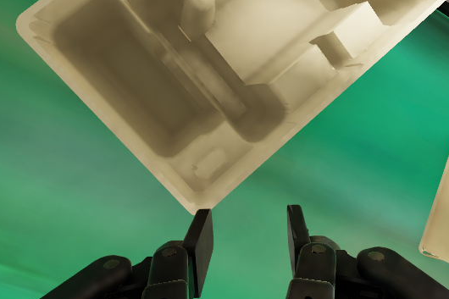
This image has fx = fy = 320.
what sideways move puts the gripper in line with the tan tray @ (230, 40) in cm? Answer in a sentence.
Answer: In the left-right direction, the tan tray @ (230, 40) is displaced from the claw by 2.0 cm to the left.
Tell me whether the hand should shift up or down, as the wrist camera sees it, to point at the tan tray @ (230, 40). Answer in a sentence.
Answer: In my own camera frame, to point at the tan tray @ (230, 40) I have to go up.
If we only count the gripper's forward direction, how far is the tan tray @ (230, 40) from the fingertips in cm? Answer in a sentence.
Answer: For the fingertips to be even with the tan tray @ (230, 40), the arm must advance 11.5 cm.
